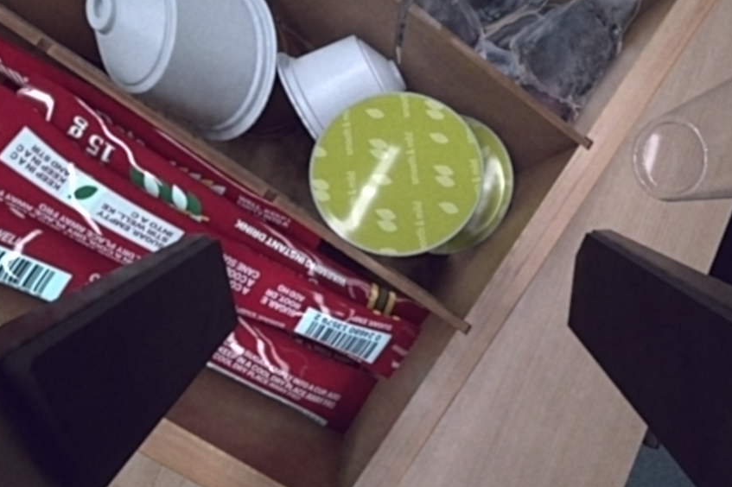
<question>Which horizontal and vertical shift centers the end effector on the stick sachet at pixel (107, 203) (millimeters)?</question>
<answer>left by 86 mm, up by 13 mm</answer>
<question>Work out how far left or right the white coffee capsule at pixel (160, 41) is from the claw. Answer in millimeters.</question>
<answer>left by 64 mm</answer>
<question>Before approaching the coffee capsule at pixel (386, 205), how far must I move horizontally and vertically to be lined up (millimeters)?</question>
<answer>left by 4 mm, up by 11 mm</answer>
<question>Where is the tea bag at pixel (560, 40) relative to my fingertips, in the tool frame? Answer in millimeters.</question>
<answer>right by 55 mm, up by 61 mm, forward by 64 mm</answer>
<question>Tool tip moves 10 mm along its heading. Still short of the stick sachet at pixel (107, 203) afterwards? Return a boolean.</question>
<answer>true</answer>
